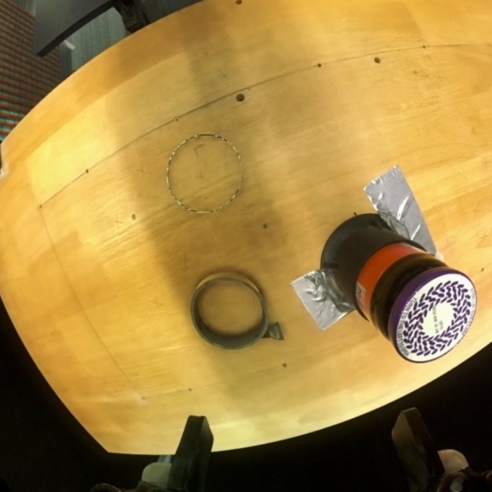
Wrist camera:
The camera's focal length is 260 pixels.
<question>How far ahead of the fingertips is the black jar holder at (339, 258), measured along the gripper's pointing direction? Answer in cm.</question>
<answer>About 15.2 cm, forward only.</answer>
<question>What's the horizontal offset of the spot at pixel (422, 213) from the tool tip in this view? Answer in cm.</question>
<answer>Close to 14.6 cm to the right.</answer>
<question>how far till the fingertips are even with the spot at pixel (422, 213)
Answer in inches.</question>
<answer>About 7.3 in along the axis.</answer>
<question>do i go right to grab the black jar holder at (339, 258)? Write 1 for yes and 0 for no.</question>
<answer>1</answer>
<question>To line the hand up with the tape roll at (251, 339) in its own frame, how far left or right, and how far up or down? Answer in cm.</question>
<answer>Go 4.4 cm to the left and 7.0 cm down.</answer>
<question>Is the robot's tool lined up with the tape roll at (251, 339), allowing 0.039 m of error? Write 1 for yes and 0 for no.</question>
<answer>0</answer>
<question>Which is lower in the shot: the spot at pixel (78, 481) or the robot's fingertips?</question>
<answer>In the shot, the spot at pixel (78, 481) appears lower than the robot's fingertips.</answer>
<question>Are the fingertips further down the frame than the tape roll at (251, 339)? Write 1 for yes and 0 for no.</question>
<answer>1.</answer>
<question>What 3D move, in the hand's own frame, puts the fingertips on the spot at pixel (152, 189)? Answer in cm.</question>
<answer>The fingertips will meet the spot at pixel (152, 189) after a gripper-frame move of 14.7 cm to the left, 8.5 cm up and 17.2 cm forward.</answer>
